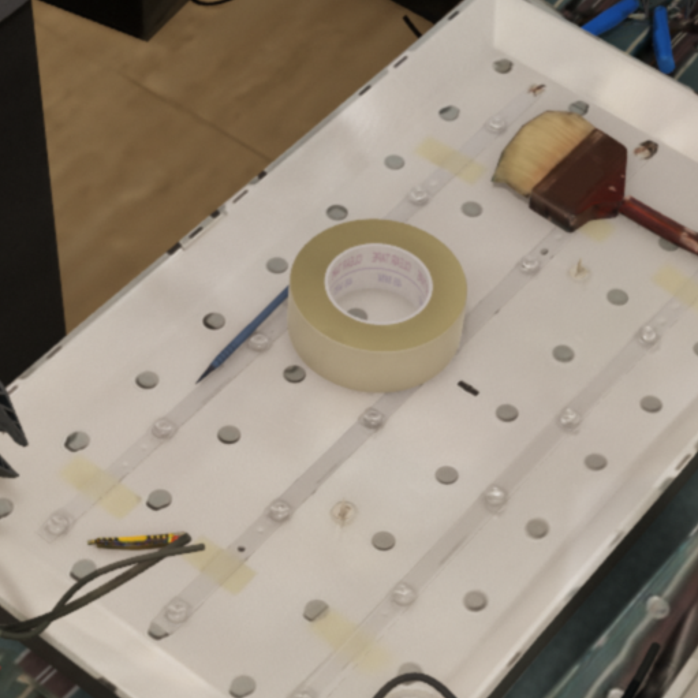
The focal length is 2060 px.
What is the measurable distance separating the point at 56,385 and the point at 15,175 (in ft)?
1.527

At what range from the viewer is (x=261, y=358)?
1549 millimetres

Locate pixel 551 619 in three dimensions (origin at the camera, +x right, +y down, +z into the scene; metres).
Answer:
(0.137, 0.183, 1.388)

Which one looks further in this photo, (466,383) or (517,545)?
(466,383)

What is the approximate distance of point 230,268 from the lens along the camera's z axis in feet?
5.250

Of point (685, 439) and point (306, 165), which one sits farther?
point (306, 165)

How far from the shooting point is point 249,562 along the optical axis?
4.698 ft

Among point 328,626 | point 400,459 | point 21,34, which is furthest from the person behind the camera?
point 21,34

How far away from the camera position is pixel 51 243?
203.6 centimetres

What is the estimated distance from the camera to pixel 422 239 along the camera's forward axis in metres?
1.569

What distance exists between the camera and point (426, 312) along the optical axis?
4.996 feet

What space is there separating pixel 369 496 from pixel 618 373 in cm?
22.5

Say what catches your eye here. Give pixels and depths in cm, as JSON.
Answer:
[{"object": "blue-handled pliers", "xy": [594, 26], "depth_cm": 180.2}, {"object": "pale yellow tape roll", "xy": [313, 295], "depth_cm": 152.6}, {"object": "wide flat paintbrush", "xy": [559, 155], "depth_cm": 167.3}]

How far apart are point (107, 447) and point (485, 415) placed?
11.02 inches

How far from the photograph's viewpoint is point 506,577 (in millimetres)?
1434

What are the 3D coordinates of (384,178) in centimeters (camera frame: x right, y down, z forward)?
(2.9, -13.9, 167.7)

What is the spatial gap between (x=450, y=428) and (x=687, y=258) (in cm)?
26.5

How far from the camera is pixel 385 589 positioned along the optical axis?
4.672 feet
